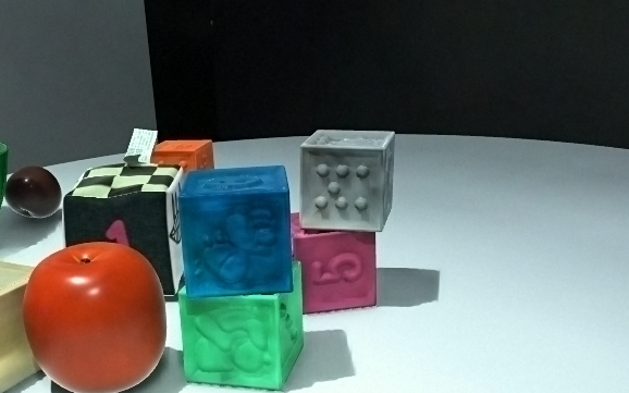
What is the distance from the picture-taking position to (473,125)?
117.9 cm

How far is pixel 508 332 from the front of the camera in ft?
1.455

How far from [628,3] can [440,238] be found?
1.695 feet

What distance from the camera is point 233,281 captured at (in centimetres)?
36.8

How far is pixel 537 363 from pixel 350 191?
5.77 inches

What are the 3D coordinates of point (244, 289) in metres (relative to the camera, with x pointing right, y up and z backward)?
(-0.036, -0.047, -0.370)

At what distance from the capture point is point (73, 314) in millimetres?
347

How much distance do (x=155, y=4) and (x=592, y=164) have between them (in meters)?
1.133

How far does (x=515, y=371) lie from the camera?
39.8cm

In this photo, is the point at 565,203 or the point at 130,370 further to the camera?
the point at 565,203

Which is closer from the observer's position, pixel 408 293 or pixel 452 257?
pixel 408 293

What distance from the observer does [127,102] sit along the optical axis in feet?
5.469

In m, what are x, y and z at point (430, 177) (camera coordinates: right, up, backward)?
(0.126, 0.020, -0.817)

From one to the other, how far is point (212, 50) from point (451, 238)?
49.90 inches

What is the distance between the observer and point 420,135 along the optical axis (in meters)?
1.059

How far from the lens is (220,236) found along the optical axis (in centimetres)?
36.1
